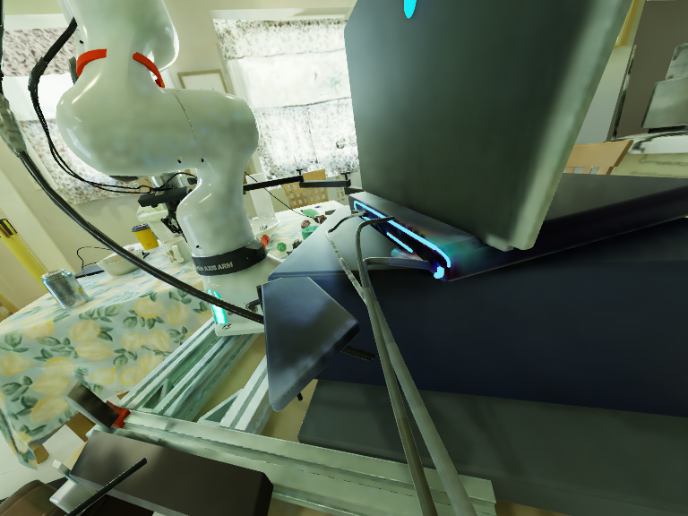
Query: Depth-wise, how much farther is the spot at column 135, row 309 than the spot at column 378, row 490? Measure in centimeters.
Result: 54.0 cm
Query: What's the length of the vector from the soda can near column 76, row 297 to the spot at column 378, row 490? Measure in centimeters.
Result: 104.4 cm
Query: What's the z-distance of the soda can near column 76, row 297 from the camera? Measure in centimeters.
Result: 75.5 cm
